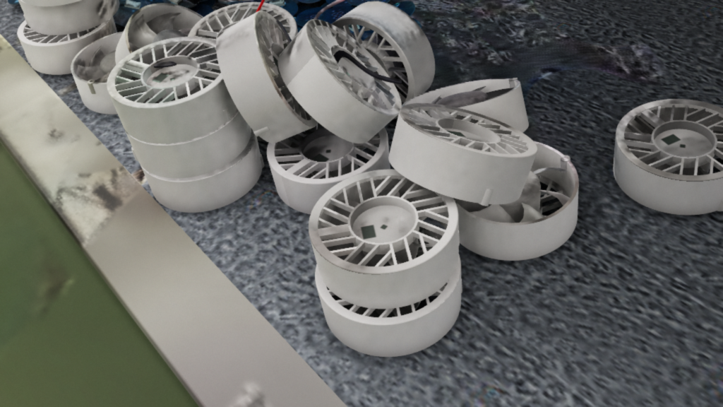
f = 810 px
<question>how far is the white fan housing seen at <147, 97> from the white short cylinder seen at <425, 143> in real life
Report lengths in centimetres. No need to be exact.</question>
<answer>17cm</answer>
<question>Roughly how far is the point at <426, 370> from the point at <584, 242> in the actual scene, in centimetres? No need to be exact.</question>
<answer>12cm</answer>
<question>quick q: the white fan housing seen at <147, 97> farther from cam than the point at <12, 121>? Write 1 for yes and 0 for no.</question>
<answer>0</answer>
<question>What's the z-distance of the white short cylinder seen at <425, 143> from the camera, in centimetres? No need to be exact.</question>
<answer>40cm</answer>
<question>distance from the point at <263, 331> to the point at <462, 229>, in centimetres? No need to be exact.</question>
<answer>12cm</answer>
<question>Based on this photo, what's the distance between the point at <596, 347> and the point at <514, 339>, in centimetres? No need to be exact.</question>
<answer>4cm</answer>
